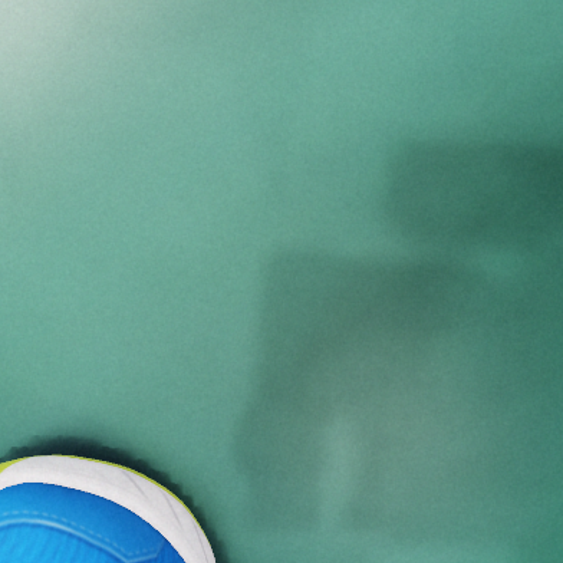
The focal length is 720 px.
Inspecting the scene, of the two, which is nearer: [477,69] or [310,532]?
[477,69]

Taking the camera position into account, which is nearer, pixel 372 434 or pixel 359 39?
pixel 359 39

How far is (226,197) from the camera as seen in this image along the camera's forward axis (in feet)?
0.73

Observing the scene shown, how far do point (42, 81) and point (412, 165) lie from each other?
0.370ft

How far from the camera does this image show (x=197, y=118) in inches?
8.36

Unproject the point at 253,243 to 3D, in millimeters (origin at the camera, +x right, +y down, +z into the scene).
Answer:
(-9, -12, 228)

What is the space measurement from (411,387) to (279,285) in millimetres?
59

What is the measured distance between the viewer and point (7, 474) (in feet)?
0.74

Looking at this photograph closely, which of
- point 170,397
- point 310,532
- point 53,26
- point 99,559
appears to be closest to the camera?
point 53,26

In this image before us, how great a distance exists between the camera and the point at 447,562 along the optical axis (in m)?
0.28

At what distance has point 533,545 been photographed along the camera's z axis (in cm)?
27.8

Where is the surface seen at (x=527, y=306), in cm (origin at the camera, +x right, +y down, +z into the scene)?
(8.2, 0.8, 24.1)

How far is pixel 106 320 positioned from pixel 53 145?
5.8 cm

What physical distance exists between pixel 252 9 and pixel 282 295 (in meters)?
0.09

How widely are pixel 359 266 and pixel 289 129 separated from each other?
50 millimetres

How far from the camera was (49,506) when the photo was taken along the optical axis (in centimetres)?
22.3

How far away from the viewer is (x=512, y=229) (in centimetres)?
23.0

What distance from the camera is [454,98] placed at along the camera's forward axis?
21.4 cm

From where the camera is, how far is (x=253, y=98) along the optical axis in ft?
0.69

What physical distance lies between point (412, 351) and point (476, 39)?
103mm

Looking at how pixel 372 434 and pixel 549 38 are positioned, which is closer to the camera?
pixel 549 38

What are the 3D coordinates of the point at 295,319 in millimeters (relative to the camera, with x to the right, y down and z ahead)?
(5, 12, 238)

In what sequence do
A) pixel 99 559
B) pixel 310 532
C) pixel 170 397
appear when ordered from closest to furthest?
pixel 99 559 < pixel 170 397 < pixel 310 532
